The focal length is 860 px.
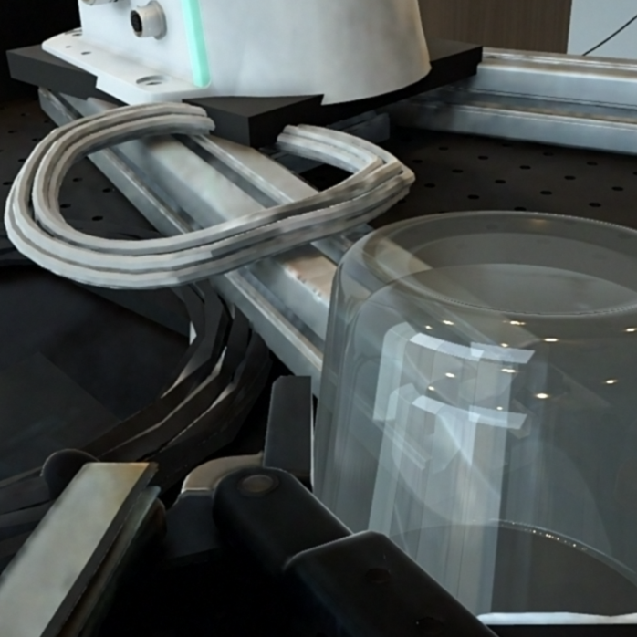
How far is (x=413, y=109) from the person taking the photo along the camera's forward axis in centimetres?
49.1

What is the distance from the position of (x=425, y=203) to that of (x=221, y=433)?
0.633ft

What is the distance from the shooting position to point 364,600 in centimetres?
8.6

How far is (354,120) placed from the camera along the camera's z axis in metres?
0.480

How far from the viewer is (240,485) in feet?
0.378

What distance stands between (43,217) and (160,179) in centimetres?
7.3

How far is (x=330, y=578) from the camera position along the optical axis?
9.0cm

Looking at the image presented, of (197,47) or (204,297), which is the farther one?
(197,47)

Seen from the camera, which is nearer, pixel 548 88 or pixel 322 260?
pixel 322 260

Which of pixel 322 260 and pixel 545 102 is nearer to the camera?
pixel 322 260

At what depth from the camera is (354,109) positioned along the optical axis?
1.319 ft

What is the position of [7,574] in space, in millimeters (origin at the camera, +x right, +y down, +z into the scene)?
(-32, 27, 91)

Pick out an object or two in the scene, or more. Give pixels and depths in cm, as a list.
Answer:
- grey cable coil (104,260): 27.0 cm

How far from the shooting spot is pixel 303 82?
382 mm

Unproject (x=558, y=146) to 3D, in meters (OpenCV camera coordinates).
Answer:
(0.133, -0.096, 0.474)

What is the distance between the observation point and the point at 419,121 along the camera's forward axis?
0.493 meters

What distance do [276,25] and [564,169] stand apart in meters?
0.170
